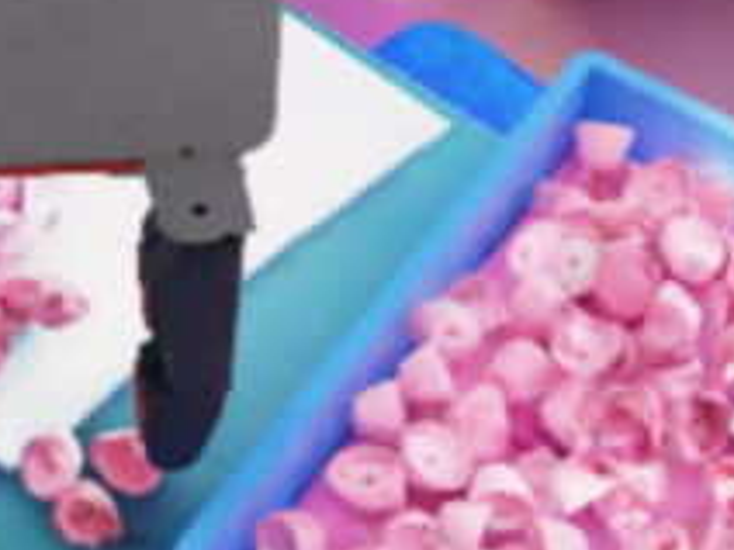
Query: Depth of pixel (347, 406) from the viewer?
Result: 32.5 inches
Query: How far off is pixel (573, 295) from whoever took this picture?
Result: 34.3 inches
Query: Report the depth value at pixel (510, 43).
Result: 81.4 inches
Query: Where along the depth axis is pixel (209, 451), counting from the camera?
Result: 33.3 inches
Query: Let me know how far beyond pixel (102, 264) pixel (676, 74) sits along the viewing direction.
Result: 45.8 inches
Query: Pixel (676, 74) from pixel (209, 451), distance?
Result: 53.0 inches
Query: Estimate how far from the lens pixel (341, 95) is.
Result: 39.2 inches
